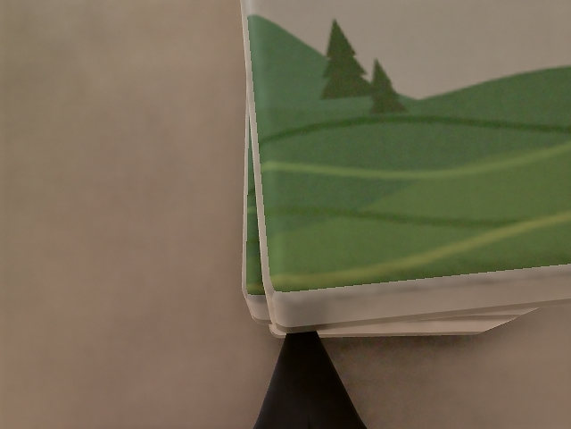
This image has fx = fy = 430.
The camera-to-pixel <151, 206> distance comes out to 132 mm.
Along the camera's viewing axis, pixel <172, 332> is 117 mm out.
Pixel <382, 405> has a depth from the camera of 109 mm.
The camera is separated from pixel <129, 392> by 111 mm.
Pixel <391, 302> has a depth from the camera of 51 mm.
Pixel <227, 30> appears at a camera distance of 163 mm.
